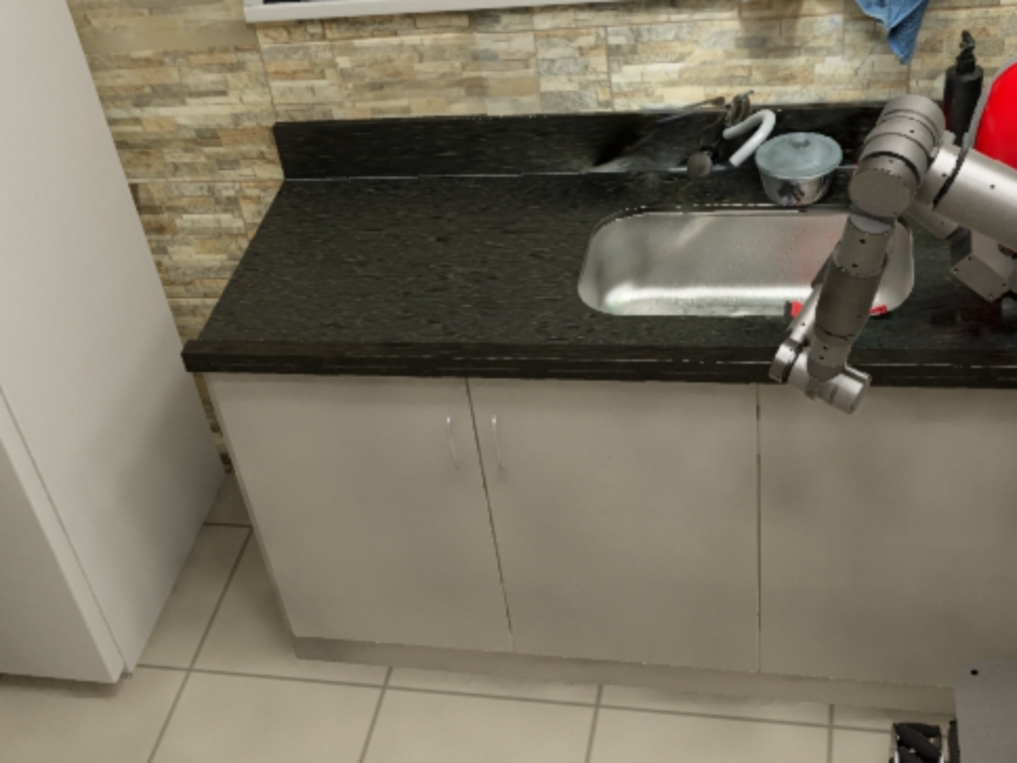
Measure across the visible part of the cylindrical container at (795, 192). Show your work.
Actual size ≈ 10.7 cm
Edges: (765, 188), (827, 188)
Size in pixels = 827 − 765 = 62 px
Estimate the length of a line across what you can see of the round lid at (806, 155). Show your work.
Actual size ≈ 14.5 cm
Edges: (756, 155), (842, 155)
Size in pixels = 842 − 756 = 86 px
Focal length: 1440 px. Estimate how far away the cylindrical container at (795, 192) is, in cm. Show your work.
Depth = focal length × actual size ÷ size in pixels = 1440 × 10.7 ÷ 62 = 248.5 cm
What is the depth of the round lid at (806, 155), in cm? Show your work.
Depth = focal length × actual size ÷ size in pixels = 1440 × 14.5 ÷ 86 = 242.8 cm
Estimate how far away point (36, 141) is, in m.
2.700
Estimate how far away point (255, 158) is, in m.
2.964
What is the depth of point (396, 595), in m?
2.880
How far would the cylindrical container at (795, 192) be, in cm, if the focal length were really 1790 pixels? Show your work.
Depth = focal length × actual size ÷ size in pixels = 1790 × 10.7 ÷ 62 = 308.9 cm
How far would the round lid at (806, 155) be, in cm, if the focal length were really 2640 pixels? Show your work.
Depth = focal length × actual size ÷ size in pixels = 2640 × 14.5 ÷ 86 = 445.1 cm
